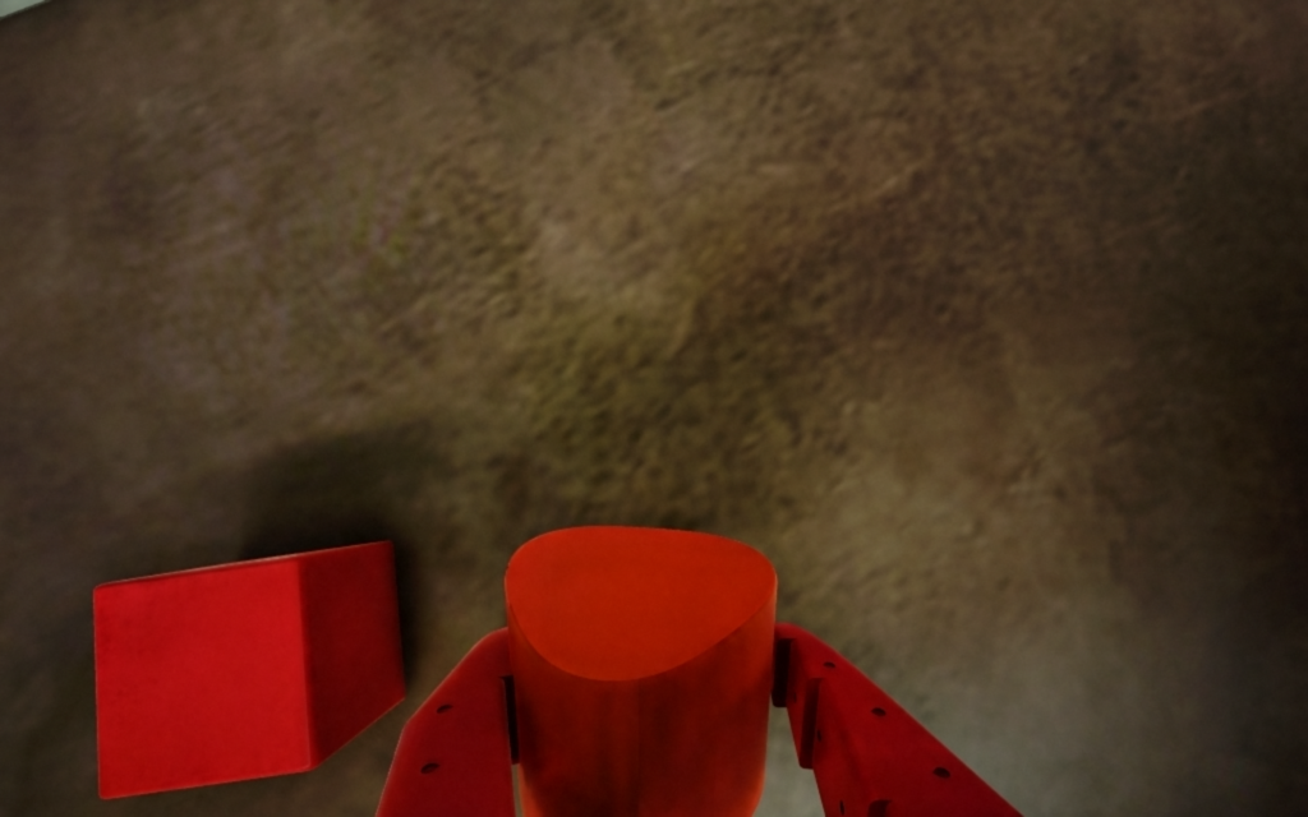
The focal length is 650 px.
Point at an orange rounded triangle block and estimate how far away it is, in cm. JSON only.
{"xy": [662, 660], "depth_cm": 7.2}
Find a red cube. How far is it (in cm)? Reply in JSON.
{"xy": [196, 701], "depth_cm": 11.0}
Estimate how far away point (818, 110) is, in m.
0.162
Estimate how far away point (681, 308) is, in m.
0.157
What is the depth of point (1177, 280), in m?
0.154
